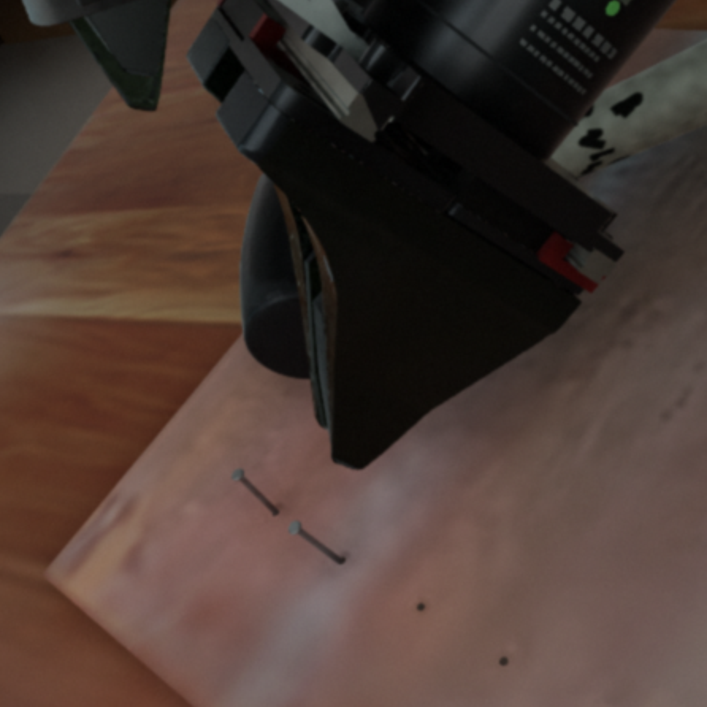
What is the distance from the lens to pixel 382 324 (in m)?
0.257

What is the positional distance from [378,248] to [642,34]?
7.6 cm

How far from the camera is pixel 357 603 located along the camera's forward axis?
327 millimetres

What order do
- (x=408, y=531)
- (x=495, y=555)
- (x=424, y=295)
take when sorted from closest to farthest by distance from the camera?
(x=424, y=295), (x=495, y=555), (x=408, y=531)

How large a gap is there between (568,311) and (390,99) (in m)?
0.088

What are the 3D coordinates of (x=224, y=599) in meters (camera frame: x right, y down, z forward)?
(-0.044, 0.084, 0.354)

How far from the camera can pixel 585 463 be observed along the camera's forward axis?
1.051 feet

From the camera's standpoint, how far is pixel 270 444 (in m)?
0.391

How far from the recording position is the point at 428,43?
223 millimetres

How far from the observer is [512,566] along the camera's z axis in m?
0.310

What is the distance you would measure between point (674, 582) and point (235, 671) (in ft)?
0.460

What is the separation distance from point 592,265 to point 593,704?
0.379 ft

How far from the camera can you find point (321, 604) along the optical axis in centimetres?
33.4

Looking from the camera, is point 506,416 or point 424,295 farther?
point 506,416

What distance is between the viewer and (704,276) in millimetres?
345

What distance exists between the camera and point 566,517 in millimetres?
312

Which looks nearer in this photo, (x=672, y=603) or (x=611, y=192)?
(x=672, y=603)

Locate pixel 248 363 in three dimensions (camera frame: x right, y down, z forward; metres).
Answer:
(-0.043, 0.004, 0.427)

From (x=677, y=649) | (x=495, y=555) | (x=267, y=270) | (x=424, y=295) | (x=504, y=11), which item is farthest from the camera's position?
(x=267, y=270)

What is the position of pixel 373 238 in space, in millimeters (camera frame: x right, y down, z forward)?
(4, -26, 233)

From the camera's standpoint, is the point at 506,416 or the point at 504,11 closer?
the point at 504,11

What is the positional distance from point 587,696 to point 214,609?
134mm

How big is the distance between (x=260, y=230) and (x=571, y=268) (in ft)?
0.528
